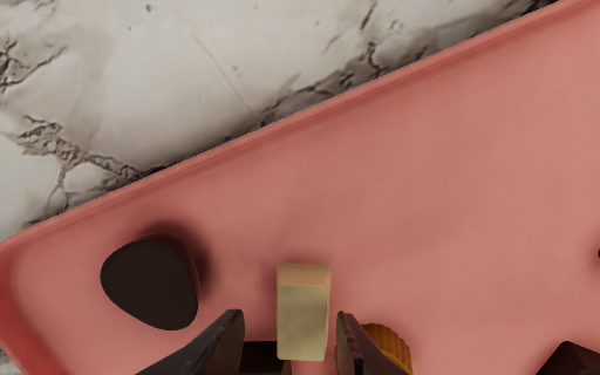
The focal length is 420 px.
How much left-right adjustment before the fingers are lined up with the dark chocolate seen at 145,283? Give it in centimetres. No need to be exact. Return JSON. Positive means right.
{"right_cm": -5}
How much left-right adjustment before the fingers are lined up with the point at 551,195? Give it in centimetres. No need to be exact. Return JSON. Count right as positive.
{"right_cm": 9}
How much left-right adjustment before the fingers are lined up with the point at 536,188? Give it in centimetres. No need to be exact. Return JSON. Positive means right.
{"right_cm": 8}
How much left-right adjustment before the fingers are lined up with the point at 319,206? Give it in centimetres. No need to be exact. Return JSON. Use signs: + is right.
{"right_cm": 1}
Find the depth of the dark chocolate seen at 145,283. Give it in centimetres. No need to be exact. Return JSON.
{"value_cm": 15}
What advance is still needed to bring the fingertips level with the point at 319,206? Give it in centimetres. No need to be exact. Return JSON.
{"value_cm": 3}
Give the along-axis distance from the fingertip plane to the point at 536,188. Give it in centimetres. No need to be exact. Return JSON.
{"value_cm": 4}
